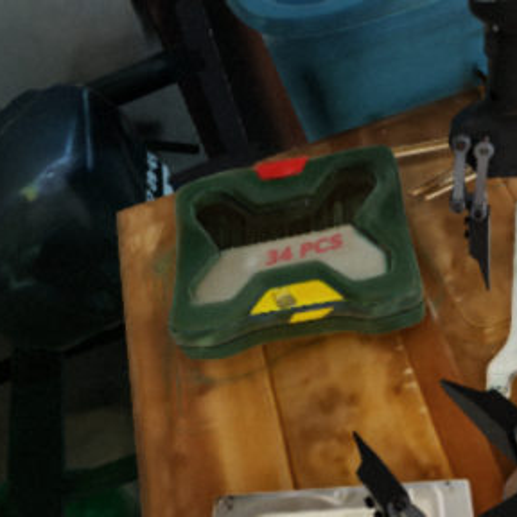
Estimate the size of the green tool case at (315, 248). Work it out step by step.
Real span ≈ 16.7 cm
Edge pixels: (176, 270), (409, 234)
Span in the image = √((409 − 176)² + (270 − 234)²) = 236 px
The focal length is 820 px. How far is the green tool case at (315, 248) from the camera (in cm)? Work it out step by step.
Distance = focal length × real span ÷ span in the image = 820 × 16.7 ÷ 236 = 58.0 cm
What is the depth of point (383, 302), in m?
0.53
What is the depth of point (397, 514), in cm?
32.3
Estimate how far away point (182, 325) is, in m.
0.56
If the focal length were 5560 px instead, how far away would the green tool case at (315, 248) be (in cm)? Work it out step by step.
Distance = focal length × real span ÷ span in the image = 5560 × 16.7 ÷ 236 = 393.4 cm
